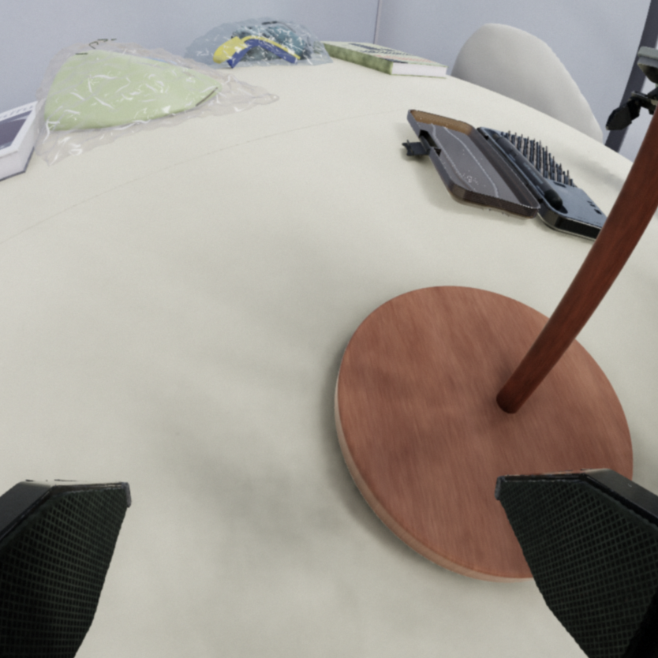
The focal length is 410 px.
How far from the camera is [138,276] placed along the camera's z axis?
20.0cm

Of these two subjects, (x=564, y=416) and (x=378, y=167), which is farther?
(x=378, y=167)

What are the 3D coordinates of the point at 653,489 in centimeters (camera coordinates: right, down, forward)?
(16.3, 7.3, 14.4)

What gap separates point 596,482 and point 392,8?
4.254ft

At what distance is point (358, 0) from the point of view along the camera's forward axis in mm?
852

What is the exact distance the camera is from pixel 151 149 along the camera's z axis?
322 millimetres

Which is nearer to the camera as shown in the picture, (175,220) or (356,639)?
(356,639)

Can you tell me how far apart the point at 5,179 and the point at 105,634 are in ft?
1.31

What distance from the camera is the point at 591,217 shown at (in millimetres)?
292

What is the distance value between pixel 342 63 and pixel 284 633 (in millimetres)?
868

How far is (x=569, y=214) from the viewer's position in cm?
28.4

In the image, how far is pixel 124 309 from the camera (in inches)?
7.19

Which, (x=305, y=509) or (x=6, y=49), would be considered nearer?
(x=305, y=509)

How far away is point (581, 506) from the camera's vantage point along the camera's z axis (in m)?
0.06

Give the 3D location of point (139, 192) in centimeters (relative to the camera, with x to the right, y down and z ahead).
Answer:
(-13.7, -10.4, 26.4)

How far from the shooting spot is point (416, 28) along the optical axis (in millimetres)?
967

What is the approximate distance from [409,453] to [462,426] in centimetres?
2.6
